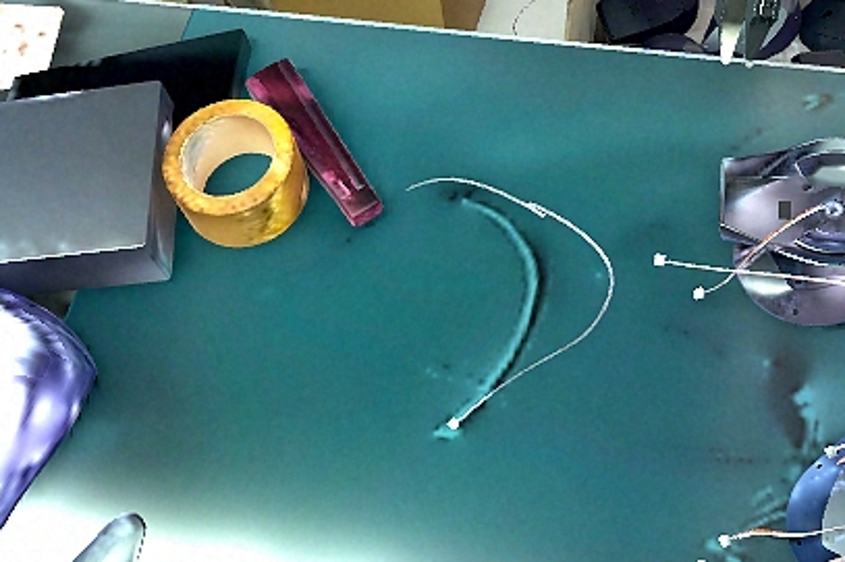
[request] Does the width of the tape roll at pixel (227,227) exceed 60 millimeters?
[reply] Yes
